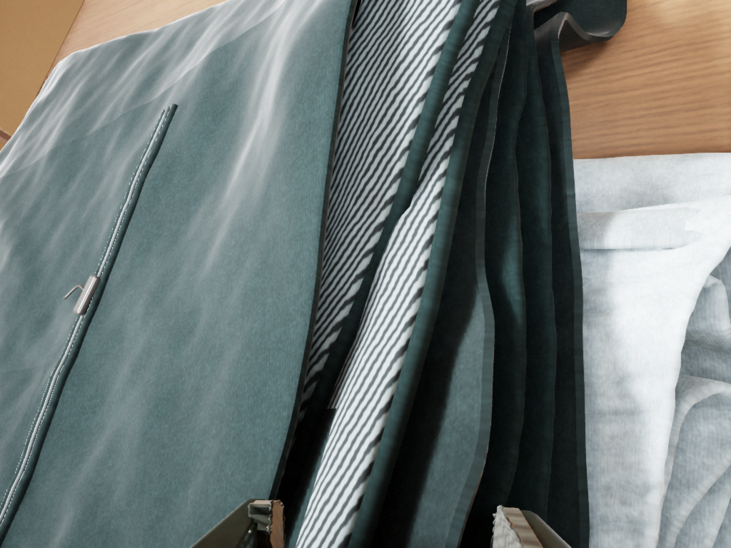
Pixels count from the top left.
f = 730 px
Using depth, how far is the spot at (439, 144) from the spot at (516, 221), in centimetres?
about 2.0 centimetres
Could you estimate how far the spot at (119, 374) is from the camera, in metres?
about 0.168 metres
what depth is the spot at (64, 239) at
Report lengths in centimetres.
about 21.7 centimetres
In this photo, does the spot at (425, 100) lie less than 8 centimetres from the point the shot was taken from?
no
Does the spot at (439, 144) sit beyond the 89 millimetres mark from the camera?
yes
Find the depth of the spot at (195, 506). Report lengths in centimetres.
about 12.4 centimetres
